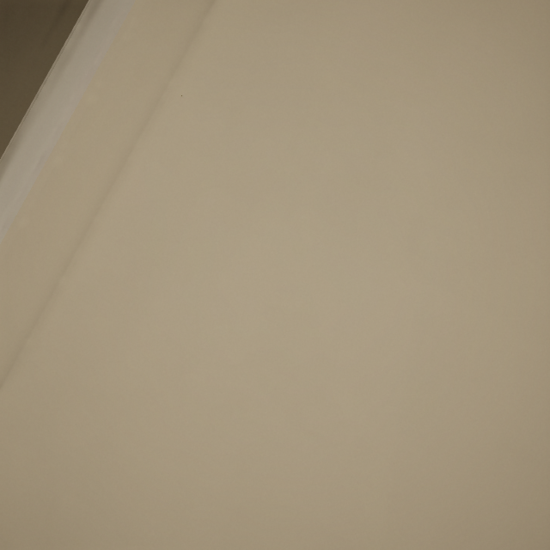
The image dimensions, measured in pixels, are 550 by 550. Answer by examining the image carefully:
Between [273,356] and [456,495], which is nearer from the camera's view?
[456,495]

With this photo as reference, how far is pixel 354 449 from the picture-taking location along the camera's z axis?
385 mm

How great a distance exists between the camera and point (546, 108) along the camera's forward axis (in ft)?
1.27

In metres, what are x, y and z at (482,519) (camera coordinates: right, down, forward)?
(0.037, 0.043, 0.360)

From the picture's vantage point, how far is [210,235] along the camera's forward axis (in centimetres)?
43.4

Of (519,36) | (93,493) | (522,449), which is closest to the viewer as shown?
(522,449)

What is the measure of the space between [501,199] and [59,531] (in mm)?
119

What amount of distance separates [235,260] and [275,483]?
54 millimetres

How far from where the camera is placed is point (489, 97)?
15.68 inches

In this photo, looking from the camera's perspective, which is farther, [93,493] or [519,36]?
[93,493]

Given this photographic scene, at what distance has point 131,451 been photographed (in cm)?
42.4

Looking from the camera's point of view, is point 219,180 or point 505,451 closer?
point 505,451

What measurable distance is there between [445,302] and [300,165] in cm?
5.6

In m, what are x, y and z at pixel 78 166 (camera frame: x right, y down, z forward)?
(-0.045, -0.025, 0.466)

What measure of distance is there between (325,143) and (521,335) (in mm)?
73

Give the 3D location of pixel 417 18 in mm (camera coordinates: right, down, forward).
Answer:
(29, -53, 420)

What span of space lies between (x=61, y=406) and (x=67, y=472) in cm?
1.7

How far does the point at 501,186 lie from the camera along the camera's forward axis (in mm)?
387

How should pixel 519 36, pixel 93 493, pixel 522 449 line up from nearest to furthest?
pixel 522 449, pixel 519 36, pixel 93 493

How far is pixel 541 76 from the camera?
0.39 m

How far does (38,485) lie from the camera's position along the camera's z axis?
0.44 metres

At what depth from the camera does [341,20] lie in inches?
17.10
